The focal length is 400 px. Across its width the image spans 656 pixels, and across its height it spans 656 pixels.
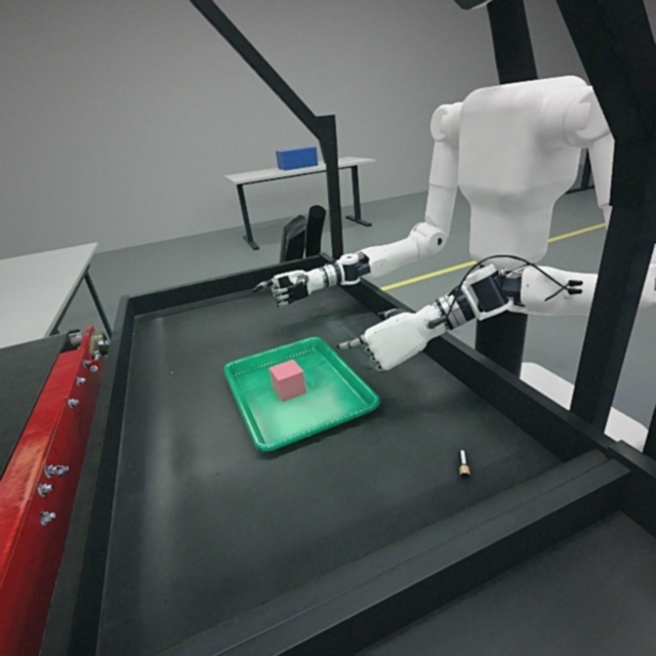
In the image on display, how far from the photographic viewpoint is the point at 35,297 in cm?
174.8

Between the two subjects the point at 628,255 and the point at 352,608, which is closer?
the point at 352,608

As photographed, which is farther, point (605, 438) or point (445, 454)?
point (445, 454)

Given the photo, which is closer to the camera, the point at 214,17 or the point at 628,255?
the point at 628,255

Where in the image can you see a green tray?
(277, 429)

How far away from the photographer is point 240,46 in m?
1.142

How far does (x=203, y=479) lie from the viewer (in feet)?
2.334

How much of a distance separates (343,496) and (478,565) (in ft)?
0.739

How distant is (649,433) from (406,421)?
1.223 feet

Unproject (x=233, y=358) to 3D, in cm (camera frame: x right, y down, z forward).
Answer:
(-25.3, 8.1, 107.7)

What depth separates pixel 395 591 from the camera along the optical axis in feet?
1.447

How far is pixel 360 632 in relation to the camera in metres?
0.443

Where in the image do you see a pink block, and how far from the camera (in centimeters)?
(293, 383), 87.2 centimeters

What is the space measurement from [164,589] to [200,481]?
0.184 m

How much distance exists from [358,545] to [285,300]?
0.682m

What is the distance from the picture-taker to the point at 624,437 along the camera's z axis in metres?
1.219

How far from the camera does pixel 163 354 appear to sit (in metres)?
1.141

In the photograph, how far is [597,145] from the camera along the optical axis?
69.1 centimetres

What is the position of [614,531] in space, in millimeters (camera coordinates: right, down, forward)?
(389, 277, 548)
